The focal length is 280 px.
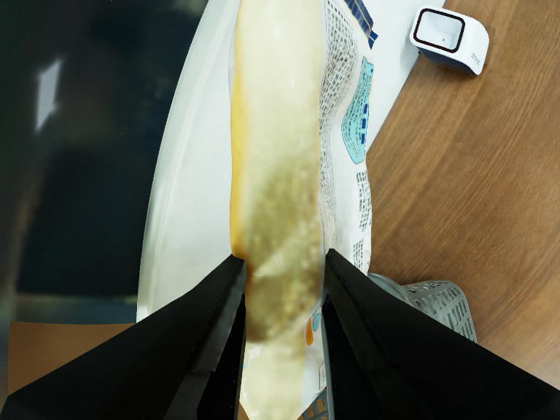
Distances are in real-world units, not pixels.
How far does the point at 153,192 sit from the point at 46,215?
193mm

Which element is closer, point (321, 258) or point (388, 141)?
point (321, 258)

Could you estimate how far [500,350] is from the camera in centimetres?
30.1

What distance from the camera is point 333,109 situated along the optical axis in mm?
101

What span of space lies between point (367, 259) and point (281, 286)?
98 mm

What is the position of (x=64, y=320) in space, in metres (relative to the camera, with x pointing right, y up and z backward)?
(-0.508, -0.261, -0.476)

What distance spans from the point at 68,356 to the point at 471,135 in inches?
33.58

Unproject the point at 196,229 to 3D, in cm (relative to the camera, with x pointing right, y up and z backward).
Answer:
(-14.4, -3.3, -46.1)

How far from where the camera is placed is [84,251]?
1.345 feet

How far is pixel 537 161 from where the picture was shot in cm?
28.0

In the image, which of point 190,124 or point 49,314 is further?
point 49,314

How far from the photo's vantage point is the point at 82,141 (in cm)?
30.7

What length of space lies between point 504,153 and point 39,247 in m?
0.787

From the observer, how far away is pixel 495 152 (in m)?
0.337

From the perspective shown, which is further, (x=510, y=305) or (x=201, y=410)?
(x=510, y=305)

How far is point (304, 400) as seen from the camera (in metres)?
0.100

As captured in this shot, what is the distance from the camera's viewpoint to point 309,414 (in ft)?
1.715

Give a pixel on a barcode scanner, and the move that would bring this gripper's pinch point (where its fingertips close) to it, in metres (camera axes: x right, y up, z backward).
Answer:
(429,30), offset (0.256, 0.329, -0.263)
